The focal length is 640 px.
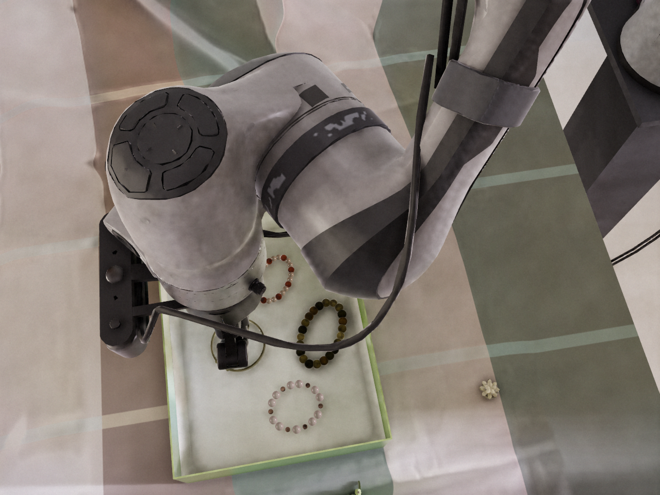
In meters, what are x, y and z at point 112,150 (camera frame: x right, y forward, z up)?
(-0.123, 0.359, 0.055)

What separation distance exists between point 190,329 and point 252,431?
133 mm

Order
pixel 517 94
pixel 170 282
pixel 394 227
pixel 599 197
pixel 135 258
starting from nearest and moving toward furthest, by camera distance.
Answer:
pixel 517 94 < pixel 394 227 < pixel 170 282 < pixel 135 258 < pixel 599 197

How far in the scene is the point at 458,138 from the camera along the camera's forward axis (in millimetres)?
346

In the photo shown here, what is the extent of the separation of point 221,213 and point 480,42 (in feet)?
0.561

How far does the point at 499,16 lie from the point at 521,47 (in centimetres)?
1.9

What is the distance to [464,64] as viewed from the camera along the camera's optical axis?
13.32 inches

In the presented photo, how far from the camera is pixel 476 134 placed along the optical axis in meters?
0.348

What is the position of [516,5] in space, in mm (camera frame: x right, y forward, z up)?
(93, 318, 120)

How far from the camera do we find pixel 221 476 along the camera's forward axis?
2.117 feet

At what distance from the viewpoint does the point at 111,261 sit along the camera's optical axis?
1.711 feet

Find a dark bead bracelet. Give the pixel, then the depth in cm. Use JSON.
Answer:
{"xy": [339, 309], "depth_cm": 71.2}

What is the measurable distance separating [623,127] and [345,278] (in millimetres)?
743

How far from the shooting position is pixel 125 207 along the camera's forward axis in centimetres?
36.3

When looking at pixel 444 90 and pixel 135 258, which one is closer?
pixel 444 90

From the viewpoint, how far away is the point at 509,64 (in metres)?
0.325

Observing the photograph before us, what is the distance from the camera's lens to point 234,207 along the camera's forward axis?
0.380 metres

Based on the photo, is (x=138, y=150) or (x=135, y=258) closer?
(x=138, y=150)
